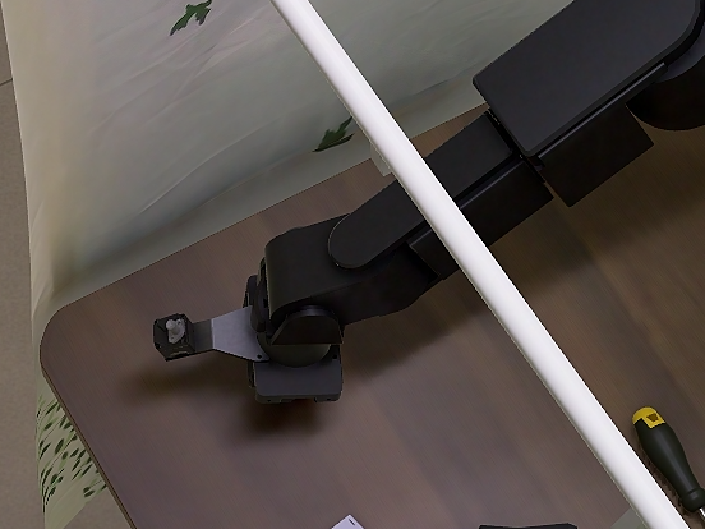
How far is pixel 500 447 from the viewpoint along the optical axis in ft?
7.05

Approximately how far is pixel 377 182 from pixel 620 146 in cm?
35.6

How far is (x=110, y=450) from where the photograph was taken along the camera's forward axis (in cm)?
213.4

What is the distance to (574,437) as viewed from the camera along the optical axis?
7.067ft

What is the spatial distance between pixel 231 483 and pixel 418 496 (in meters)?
0.14

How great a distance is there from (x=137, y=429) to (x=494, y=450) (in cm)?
27.9

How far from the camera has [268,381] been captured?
2050 millimetres

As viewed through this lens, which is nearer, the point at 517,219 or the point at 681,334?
the point at 517,219

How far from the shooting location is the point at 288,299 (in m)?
1.97

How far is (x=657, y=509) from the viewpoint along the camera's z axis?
1.07 meters

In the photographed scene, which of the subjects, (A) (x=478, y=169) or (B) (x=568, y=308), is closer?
(A) (x=478, y=169)

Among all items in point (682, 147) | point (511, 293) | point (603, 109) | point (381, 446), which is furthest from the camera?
point (682, 147)

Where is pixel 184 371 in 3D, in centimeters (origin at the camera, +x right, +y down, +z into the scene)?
(-13.2, 8.4, 216.8)

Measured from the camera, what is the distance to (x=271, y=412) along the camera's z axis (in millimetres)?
2155

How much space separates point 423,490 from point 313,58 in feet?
3.26

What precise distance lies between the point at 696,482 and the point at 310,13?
3.351ft

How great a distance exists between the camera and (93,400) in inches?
84.78

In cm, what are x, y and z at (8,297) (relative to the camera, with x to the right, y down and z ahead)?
(-37.8, 3.6, 302.3)

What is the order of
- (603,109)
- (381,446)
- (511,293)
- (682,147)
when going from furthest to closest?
(682,147)
(381,446)
(603,109)
(511,293)

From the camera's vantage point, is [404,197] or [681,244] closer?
[404,197]

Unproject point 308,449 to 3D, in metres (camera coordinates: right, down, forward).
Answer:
(-0.034, 0.143, 2.141)

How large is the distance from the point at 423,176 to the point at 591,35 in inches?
31.11

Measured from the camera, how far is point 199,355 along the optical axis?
217.5 cm
